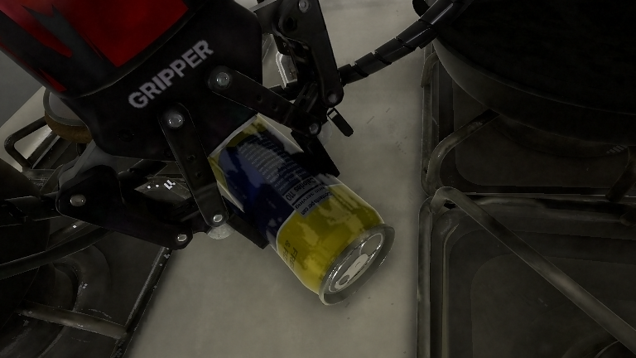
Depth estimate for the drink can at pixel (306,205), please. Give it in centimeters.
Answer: 16.5
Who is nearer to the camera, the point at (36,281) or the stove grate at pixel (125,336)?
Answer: stove grate at pixel (125,336)
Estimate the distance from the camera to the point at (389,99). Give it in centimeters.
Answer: 28.1
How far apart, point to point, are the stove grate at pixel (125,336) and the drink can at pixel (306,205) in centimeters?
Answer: 14.1
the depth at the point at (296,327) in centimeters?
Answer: 18.7
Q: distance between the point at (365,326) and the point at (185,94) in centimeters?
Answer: 15.0
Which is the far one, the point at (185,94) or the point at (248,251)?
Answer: point at (248,251)
